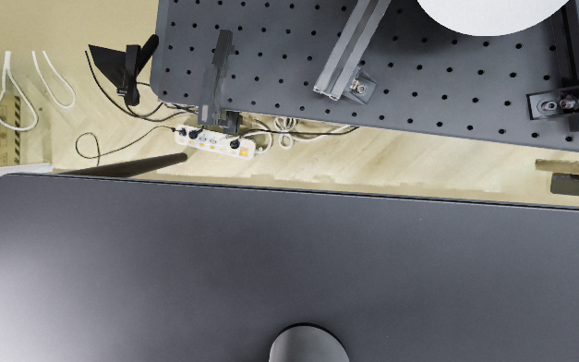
Query: What distance separates pixel (379, 104) from the camera?
Result: That's 362 mm.
Query: Please give distance of pixel (20, 214) from pixel (379, 104).
Result: Around 533 mm, point to point.
Query: What distance separates pixel (191, 326) from the camera?
Result: It's roughly 415 mm from the lens.
Query: quick q: pixel (20, 214) under 600 mm from the cam? Yes or no?
Result: yes
Query: Who's closer to the camera, pixel (210, 34) or pixel (462, 15)?
Result: Pixel (462, 15).
Query: Let me know whether pixel (336, 199) is farther from the camera than 600 mm. Yes or no?
Result: no
Query: What's the range from the camera to pixel (548, 295)?
Result: Depth: 390 mm.
